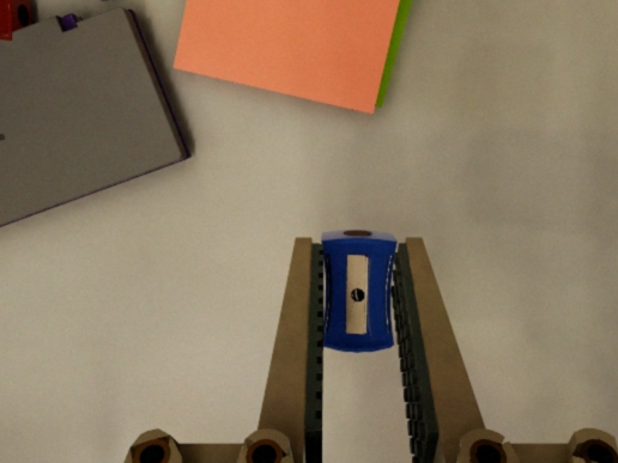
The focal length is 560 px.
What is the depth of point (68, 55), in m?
0.20
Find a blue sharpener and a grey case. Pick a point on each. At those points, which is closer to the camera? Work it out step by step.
Blue sharpener: at (352, 296), depth: about 15.0 cm
Grey case: at (44, 111), depth: about 20.2 cm
Compare the depths: 15.0 < 20.2
Closer to the camera: blue sharpener
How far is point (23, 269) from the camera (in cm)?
22.4
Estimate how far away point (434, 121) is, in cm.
21.7
